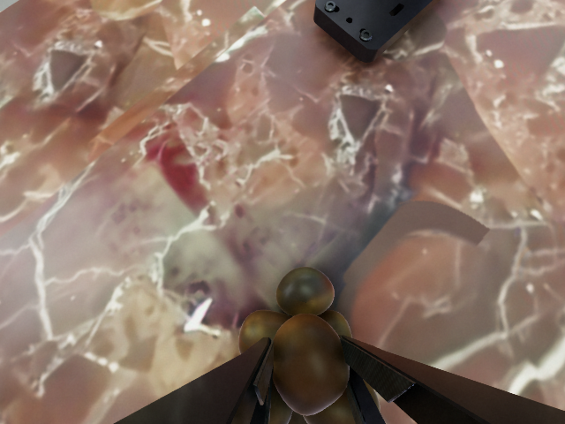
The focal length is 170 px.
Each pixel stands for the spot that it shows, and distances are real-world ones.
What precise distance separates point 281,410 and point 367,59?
0.803 ft

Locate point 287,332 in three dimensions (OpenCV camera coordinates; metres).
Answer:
(0.002, 0.060, 0.084)

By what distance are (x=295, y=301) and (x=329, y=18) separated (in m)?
0.219

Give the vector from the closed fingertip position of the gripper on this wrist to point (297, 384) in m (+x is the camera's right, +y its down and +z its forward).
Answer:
(-0.006, 0.000, -0.017)

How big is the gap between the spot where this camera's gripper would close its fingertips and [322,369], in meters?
0.019

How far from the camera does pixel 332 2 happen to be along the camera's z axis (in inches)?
5.37

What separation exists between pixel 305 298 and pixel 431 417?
0.230ft

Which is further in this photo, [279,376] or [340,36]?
[340,36]

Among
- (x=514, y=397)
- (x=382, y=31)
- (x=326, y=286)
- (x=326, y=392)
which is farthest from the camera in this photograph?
(x=382, y=31)

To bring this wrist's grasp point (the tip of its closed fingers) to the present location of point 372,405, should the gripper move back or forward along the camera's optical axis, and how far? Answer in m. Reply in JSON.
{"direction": "back", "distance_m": 0.022}

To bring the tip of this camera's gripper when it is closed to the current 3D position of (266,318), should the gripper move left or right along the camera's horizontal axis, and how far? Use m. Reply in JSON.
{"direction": "left", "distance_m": 0.023}

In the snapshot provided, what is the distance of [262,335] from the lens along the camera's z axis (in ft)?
0.338

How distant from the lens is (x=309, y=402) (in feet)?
0.239

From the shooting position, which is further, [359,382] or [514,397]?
[359,382]

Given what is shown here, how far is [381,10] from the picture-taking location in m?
0.137

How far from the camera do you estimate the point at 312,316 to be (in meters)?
0.087

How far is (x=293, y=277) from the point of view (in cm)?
11.0

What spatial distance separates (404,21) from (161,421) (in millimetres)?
249

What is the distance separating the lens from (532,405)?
0.109ft

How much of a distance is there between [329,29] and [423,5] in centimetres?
7.7

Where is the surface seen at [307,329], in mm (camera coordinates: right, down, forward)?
(12, 57, 82)

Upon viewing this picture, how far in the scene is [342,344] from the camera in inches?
3.19

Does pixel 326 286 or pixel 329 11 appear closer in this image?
pixel 326 286

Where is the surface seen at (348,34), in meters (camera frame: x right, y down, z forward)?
(0.053, -0.143, 0.135)

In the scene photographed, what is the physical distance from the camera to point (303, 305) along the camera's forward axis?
10.6 centimetres

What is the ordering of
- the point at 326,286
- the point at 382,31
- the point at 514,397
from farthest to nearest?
1. the point at 382,31
2. the point at 326,286
3. the point at 514,397

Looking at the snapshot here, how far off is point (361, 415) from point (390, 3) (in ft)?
0.879
